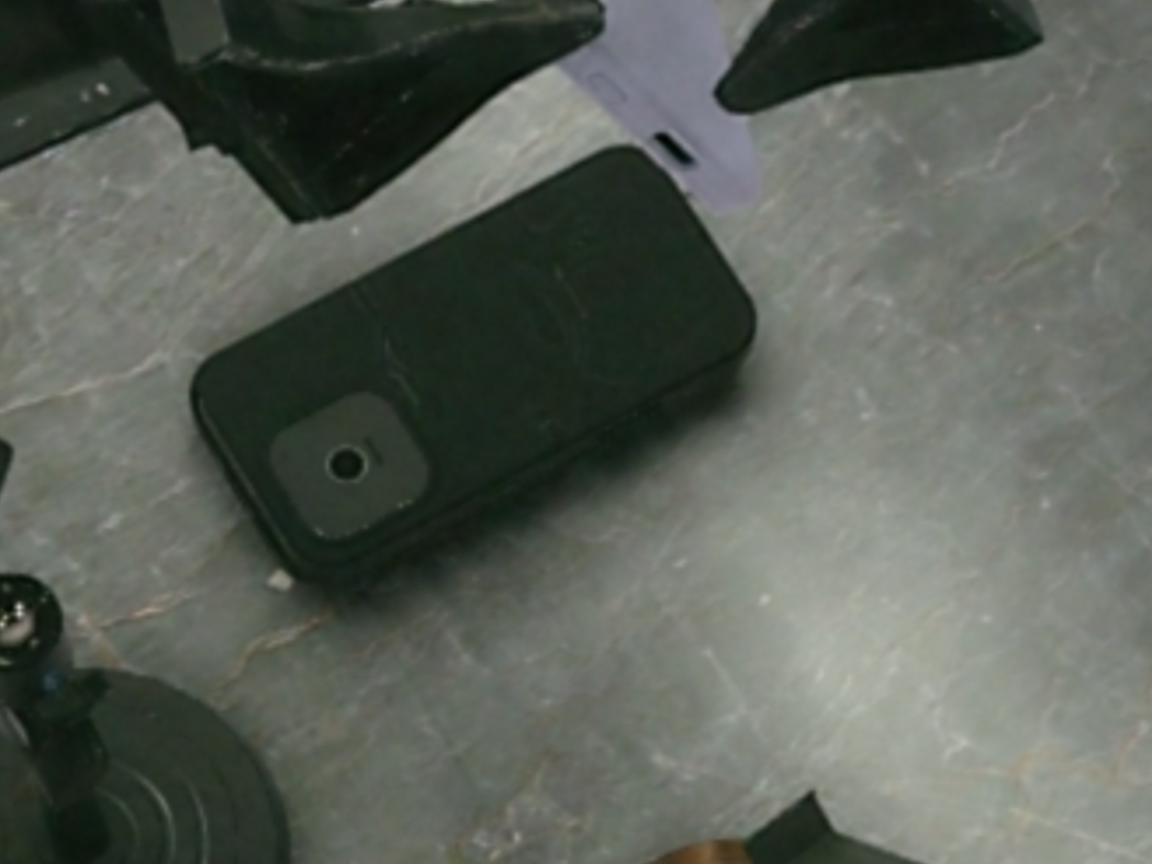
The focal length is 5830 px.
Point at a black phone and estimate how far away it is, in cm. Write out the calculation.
Position in the image: (376, 393)
Opposite edges: (245, 484), (710, 234)
Size in the image = √((710 - 245)² + (484 - 234)²) = 528 px
Actual size ≈ 15.2 cm
Depth = focal length × actual size / size in the image = 5830 × 15.2 / 528 = 167.8 cm
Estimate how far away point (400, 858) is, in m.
1.626
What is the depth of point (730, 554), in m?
1.657
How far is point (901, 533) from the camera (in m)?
1.661
